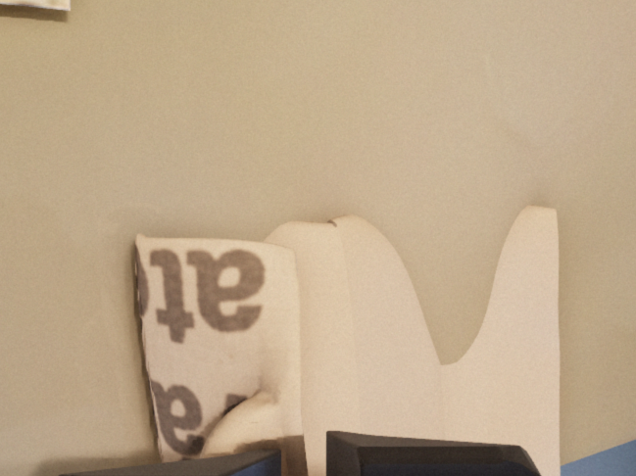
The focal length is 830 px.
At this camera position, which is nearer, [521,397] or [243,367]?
[243,367]

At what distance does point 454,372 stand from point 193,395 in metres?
0.095

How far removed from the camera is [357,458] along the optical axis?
0.295 ft

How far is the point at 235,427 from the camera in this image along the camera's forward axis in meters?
0.151

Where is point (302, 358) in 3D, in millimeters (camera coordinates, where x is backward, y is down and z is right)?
(-198, 29, -4)

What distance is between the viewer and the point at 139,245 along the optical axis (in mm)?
169

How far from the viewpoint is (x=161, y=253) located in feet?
0.538

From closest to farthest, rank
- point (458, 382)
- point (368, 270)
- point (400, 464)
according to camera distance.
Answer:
point (400, 464), point (368, 270), point (458, 382)

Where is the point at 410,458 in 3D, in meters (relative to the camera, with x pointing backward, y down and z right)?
(-0.086, 0.023, 0.010)

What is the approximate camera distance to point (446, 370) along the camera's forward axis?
0.236 metres

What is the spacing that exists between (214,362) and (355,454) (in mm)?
75

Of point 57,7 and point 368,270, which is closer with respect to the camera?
point 57,7

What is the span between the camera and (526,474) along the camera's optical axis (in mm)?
86

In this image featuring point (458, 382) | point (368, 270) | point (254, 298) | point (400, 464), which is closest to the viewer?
point (400, 464)

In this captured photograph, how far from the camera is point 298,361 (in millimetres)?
153

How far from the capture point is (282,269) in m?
0.158

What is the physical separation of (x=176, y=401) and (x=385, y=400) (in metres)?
0.063

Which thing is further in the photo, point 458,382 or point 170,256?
point 458,382

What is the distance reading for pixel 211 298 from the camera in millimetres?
160

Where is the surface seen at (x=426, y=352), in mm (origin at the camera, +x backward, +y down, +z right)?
(-230, 32, 30)

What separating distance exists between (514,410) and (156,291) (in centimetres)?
12.8

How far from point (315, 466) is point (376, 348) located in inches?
1.29

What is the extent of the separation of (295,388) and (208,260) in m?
0.030
